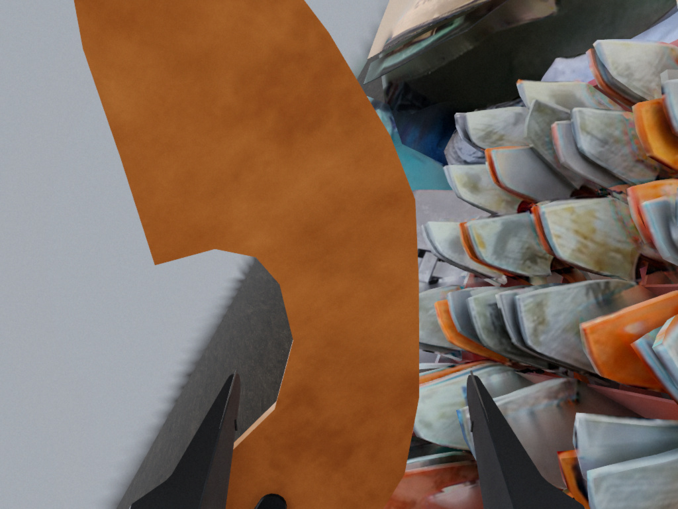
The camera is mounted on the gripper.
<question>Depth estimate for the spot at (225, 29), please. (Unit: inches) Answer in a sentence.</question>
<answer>From the lens, the spot at (225, 29) is about 4.3 in away.</answer>
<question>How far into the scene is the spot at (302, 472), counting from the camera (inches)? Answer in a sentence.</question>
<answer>From where the picture was taken, the spot at (302, 472) is about 5.4 in away.</answer>
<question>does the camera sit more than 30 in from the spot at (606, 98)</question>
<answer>no</answer>
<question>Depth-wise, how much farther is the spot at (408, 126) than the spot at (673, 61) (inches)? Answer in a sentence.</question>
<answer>The difference in camera distance, the spot at (408, 126) minus the spot at (673, 61), is 33.0 in.</answer>
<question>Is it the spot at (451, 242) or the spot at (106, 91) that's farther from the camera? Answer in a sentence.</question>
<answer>Comparing the spot at (106, 91) and the spot at (451, 242), the more distant object is the spot at (451, 242).</answer>
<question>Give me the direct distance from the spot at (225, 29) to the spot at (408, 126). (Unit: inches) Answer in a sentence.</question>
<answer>Measured point to point, the spot at (225, 29) and the spot at (408, 126) are 45.1 in apart.</answer>
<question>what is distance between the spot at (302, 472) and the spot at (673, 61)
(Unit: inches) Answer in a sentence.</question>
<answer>Taking depth into account, the spot at (302, 472) and the spot at (673, 61) are 16.0 in apart.</answer>
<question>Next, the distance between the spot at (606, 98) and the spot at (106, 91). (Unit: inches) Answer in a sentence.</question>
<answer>From the spot at (606, 98) to the spot at (106, 91) it is 18.5 in.</answer>
